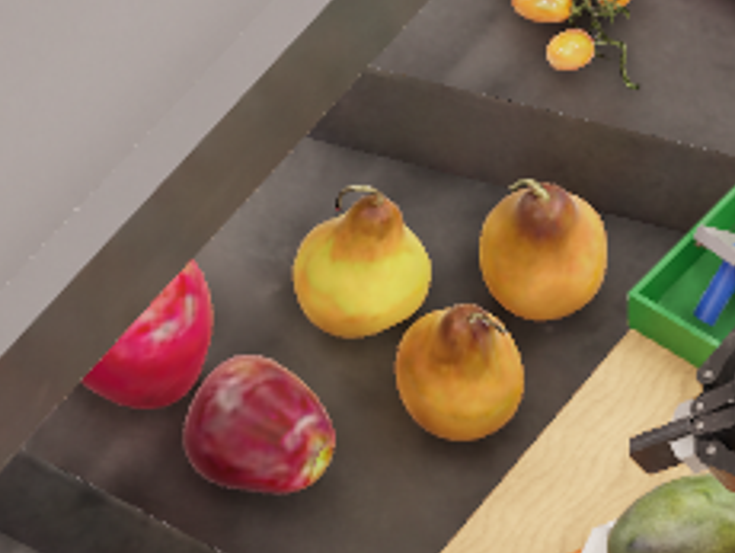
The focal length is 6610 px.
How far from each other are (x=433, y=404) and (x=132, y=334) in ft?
0.577

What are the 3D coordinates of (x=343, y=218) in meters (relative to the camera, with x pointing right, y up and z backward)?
(-0.014, 0.033, -3.817)

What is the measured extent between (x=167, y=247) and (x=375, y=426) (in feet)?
2.126

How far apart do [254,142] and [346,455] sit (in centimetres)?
61.5

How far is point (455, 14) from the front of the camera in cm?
401.5

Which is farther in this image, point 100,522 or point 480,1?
point 480,1

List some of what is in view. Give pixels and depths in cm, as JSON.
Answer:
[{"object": "orange brown pear", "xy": [468, 378], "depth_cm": 376.0}]

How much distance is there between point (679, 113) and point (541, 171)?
10.1 centimetres

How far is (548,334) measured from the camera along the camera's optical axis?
12.649 feet

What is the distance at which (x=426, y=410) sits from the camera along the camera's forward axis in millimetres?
3776

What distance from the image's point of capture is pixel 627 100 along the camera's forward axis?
13.012ft

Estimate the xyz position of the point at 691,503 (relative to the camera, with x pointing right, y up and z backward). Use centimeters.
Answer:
(17.6, -12.3, -357.9)

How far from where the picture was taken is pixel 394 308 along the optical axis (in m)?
3.828

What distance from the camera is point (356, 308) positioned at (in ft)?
12.532

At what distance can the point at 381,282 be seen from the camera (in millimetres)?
3816

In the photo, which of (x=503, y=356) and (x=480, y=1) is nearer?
(x=503, y=356)

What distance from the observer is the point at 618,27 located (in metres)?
4.003
